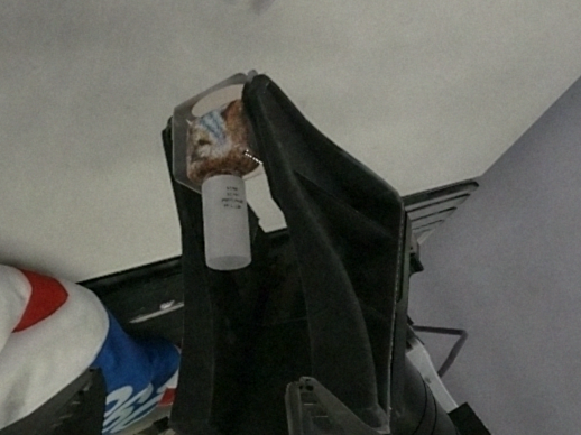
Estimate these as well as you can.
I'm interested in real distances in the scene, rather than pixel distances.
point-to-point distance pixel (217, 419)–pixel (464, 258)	0.757 m
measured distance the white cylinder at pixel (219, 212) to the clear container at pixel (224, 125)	0.031 m
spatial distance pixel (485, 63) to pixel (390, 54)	0.143 m
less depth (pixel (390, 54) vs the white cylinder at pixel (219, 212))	the white cylinder at pixel (219, 212)
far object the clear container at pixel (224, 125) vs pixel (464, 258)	pixel (464, 258)
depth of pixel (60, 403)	0.107 m
